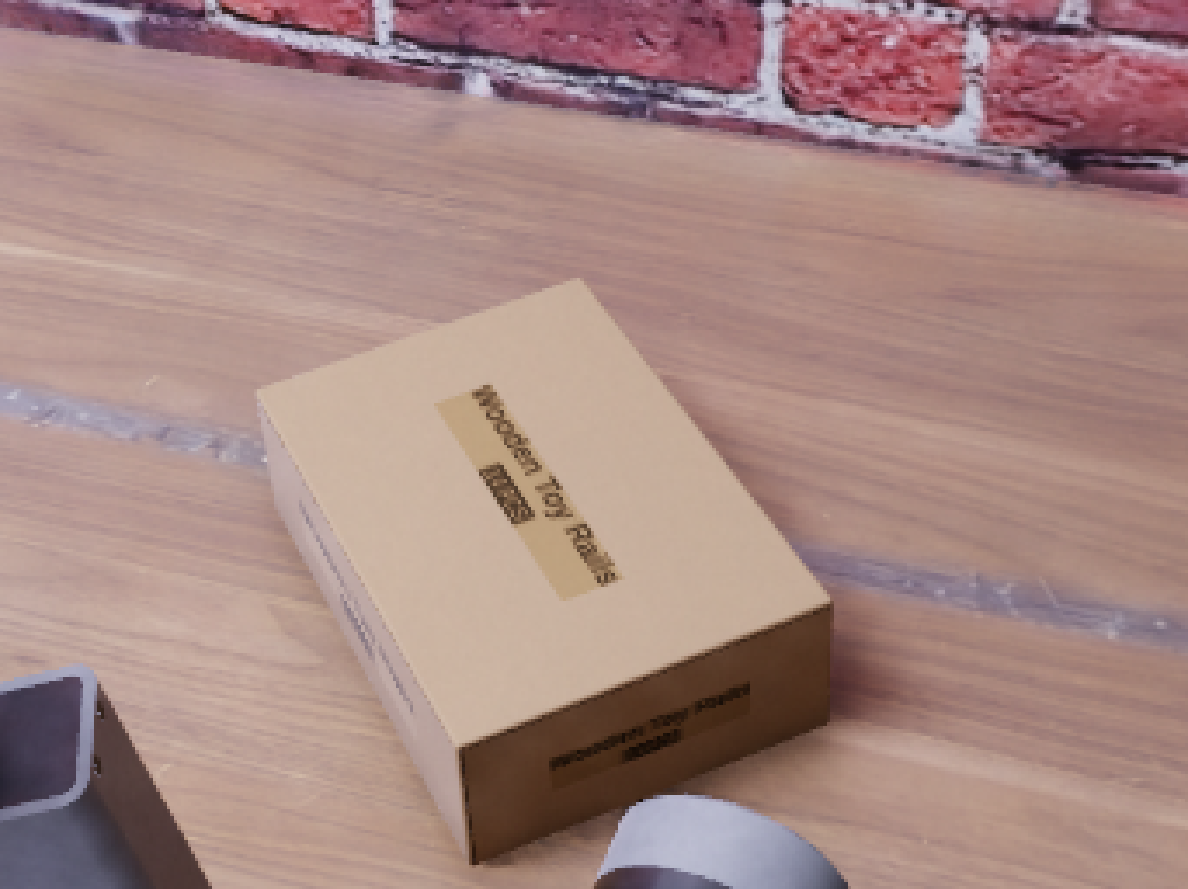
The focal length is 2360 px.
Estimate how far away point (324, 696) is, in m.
0.91
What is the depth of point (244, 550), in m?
0.98
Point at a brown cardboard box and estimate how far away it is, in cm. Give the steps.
Location: (599, 612)
Edge pixels: (358, 656), (722, 460)
Size in pixels = sqrt((722 - 358)^2 + (656 - 460)^2) = 413 px
Actual size ≈ 15.6 cm
Distance from the camera = focal length * actual size / size in pixels = 2360 * 15.6 / 413 = 89.1 cm
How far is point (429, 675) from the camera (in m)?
0.83
